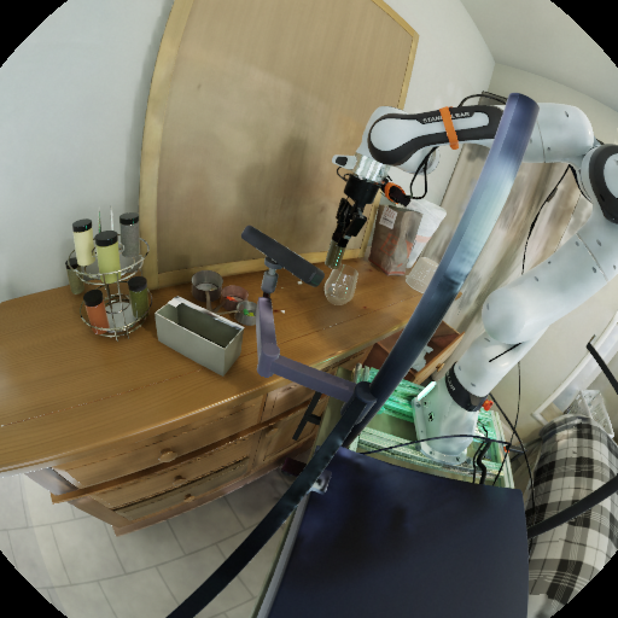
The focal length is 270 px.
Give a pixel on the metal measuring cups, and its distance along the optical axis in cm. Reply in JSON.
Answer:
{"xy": [198, 279], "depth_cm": 67.9}

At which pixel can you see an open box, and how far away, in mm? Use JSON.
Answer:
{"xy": [178, 333], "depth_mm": 470}

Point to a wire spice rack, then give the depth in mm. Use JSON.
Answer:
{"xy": [121, 319], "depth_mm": 510}

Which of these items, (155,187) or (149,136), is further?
(155,187)

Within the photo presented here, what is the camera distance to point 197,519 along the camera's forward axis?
0.831 meters

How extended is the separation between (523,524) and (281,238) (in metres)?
0.947

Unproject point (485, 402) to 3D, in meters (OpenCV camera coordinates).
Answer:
(0.396, 0.210, 0.490)

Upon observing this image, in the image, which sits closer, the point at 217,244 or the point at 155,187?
the point at 155,187

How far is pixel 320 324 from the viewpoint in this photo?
0.705 meters

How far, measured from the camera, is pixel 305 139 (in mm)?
683

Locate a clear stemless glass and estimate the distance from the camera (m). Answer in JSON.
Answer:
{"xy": [337, 292], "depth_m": 0.752}

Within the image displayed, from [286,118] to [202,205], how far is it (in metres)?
0.331

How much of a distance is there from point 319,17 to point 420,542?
114.9cm

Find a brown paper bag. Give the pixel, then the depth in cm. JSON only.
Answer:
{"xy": [389, 222], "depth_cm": 101.3}

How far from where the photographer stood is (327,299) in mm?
812

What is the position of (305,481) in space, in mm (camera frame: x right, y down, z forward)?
(-3, 184, 248)

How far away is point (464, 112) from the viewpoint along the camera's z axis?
29.2 cm

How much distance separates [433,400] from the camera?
0.567 meters

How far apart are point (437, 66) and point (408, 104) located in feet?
1.066

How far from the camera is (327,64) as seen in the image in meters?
0.561

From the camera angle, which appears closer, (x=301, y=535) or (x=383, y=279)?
(x=301, y=535)

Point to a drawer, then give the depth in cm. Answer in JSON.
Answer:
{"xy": [169, 499], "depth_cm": 66.8}

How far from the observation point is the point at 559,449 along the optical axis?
0.846 m
